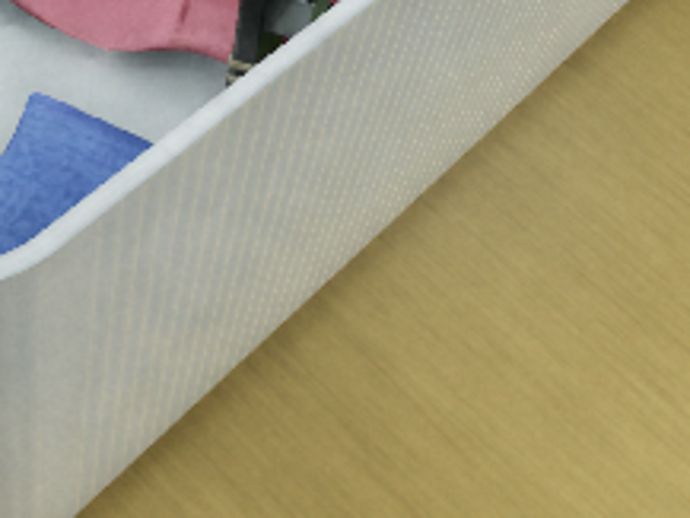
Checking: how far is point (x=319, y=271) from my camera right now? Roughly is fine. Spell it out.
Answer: forty-one centimetres
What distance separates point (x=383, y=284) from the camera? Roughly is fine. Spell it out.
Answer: forty-three centimetres
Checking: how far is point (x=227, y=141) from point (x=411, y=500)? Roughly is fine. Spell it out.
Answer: fifteen centimetres
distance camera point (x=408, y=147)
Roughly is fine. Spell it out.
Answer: thirty-nine centimetres
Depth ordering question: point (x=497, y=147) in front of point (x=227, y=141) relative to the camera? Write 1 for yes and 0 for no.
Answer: 0
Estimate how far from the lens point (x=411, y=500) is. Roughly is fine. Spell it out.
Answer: thirty-nine centimetres
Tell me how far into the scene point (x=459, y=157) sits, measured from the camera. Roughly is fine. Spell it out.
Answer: forty-five centimetres
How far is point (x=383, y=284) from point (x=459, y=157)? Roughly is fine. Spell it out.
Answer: five centimetres
